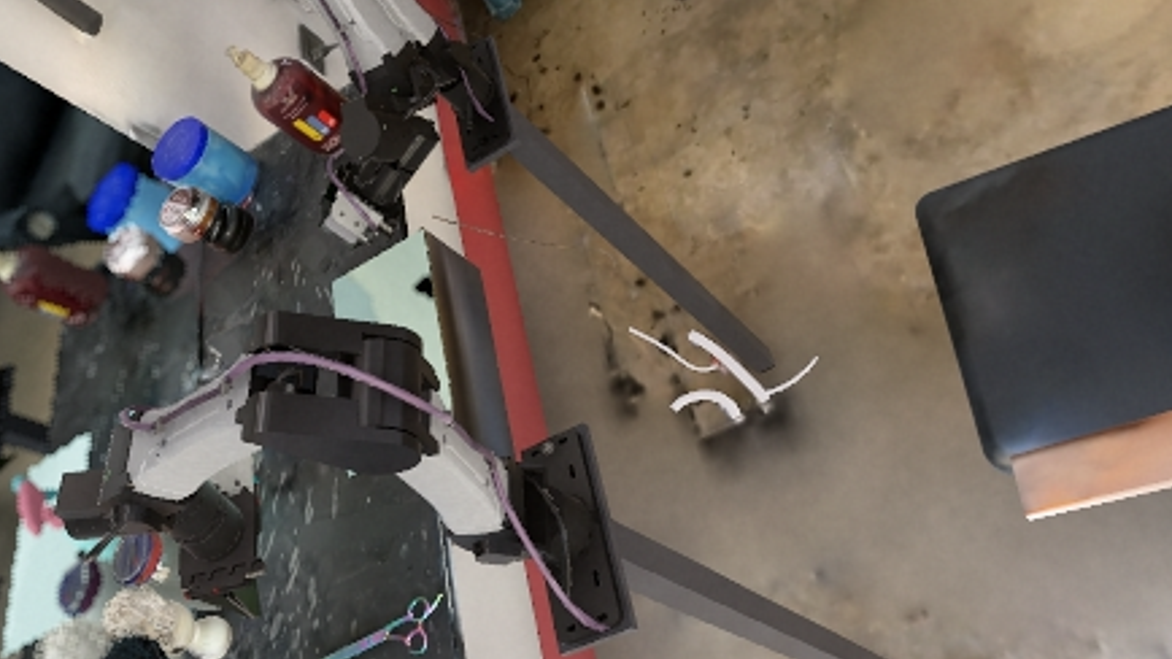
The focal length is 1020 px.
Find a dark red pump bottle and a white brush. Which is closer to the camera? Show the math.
Dark red pump bottle: at (293, 93), depth: about 146.6 cm
White brush: at (182, 636), depth: about 116.8 cm
Depths: 116.8 < 146.6
Closer: white brush
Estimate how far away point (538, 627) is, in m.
1.94
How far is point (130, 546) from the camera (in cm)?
119.4
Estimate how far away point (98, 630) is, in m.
1.17
